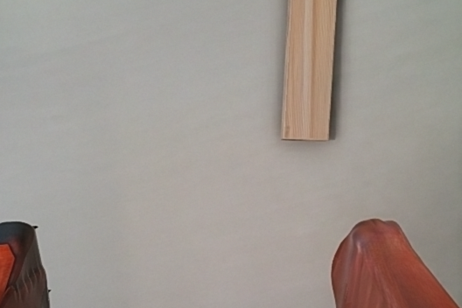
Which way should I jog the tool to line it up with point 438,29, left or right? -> right
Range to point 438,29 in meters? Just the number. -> 0.236
